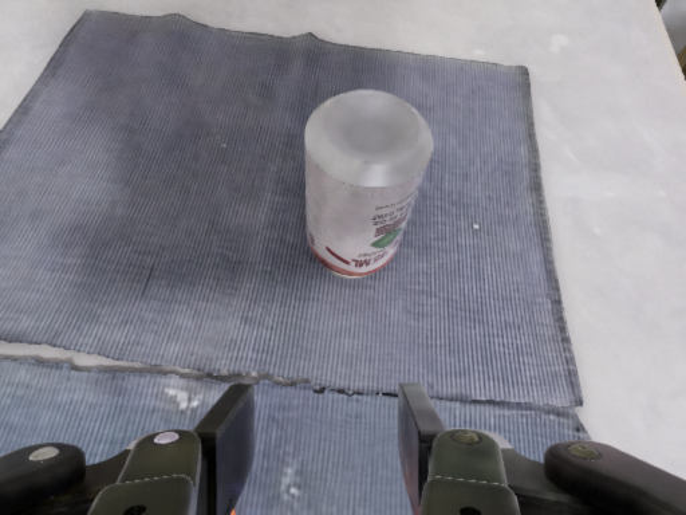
The z-distance from the camera to the point at (515, 311) is 30.6 centimeters.
Between the point at (83, 117) and the point at (282, 280), the object deeper in the scene is the point at (83, 117).
Measured from the camera, the point at (503, 113) is 40.0 centimeters away.
From the lens, the point at (414, 439) is about 9.3 centimeters away.
Measured from the camera, the point at (78, 492) is 7.1 centimeters away.
The point at (493, 90) appears at a camera distance of 41.4 centimeters.
